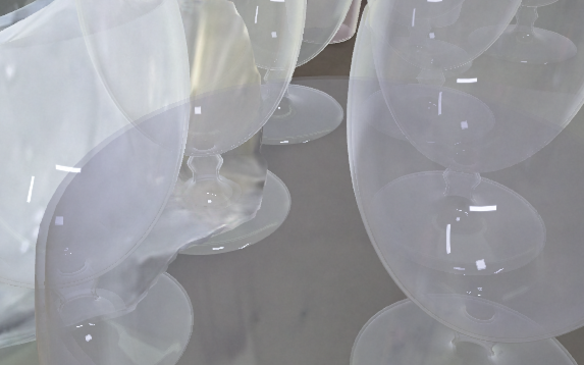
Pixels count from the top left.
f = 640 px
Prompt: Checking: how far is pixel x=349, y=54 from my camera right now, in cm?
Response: 39.9

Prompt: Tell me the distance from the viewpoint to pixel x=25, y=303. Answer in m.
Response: 0.204

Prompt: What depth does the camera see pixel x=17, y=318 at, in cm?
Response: 19.8

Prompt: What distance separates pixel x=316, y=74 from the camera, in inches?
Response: 14.7

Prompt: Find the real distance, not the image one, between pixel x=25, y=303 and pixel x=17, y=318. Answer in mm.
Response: 7

